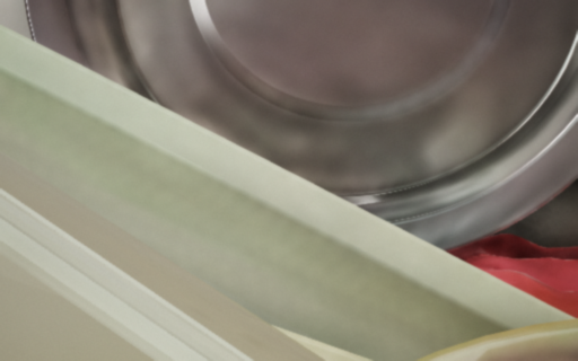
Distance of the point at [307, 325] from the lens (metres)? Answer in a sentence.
Along the camera's viewing axis, the point at [307, 325] is 0.417 m out.
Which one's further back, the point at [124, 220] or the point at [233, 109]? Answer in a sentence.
Of the two, the point at [124, 220] and the point at [233, 109], the farther is the point at [233, 109].
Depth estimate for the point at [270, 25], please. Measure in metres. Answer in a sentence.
The depth at the point at [270, 25] is 0.487 m.
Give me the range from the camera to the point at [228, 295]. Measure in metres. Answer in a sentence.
From where the picture was taken, the point at [228, 295] is about 0.421 m away.
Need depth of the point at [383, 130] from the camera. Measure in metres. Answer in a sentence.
The depth at the point at [383, 130] is 0.480 m.
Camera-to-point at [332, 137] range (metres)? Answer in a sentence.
The point at [332, 137] sits 0.481 m from the camera.
